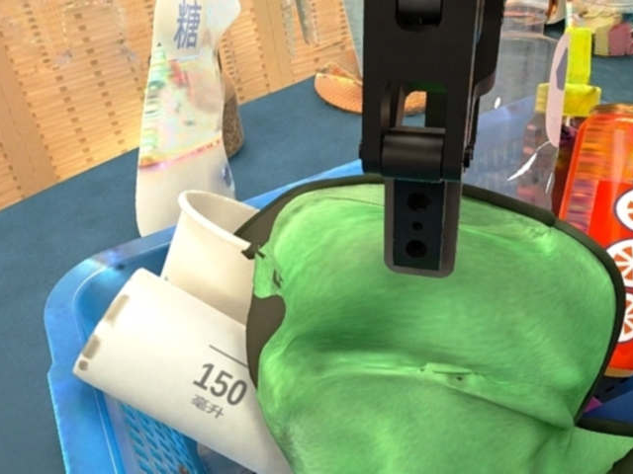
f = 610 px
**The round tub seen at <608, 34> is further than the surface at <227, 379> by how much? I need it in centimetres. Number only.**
43

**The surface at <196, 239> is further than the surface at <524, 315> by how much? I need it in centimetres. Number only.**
6

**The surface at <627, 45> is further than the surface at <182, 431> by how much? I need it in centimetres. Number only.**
43

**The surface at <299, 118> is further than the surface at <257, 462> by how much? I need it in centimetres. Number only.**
39

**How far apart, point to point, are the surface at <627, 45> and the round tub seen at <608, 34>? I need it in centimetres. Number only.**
3

